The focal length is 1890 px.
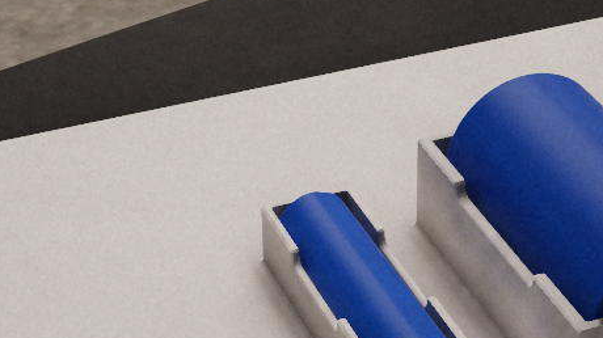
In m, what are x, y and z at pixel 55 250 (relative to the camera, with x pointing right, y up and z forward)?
(-0.047, -0.016, 0.366)

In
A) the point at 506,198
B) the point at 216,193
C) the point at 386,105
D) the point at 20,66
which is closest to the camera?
the point at 506,198

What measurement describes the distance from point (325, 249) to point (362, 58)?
0.110 m

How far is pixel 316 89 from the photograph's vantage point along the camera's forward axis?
0.416 metres

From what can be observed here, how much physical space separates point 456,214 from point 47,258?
7.9 cm

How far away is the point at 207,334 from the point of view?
1.123ft

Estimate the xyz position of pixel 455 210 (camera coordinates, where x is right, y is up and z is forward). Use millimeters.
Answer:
(28, -8, 349)

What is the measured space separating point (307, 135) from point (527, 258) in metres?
0.083

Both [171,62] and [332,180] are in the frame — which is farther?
[171,62]

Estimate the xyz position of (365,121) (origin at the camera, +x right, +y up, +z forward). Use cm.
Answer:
(1.4, 1.0, 40.4)

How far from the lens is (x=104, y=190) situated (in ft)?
1.258

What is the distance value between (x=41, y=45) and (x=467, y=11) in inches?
70.62

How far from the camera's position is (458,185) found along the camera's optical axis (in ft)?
1.137

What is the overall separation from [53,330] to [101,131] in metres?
0.070

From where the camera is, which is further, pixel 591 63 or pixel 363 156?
pixel 591 63

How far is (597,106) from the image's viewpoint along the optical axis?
0.348 metres

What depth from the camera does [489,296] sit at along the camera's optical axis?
0.342 meters

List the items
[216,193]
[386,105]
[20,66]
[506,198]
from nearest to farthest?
1. [506,198]
2. [216,193]
3. [386,105]
4. [20,66]

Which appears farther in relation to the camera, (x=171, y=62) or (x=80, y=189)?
(x=171, y=62)

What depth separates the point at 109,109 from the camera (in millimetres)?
423

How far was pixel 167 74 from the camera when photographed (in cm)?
43.6

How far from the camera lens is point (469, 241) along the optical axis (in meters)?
0.345
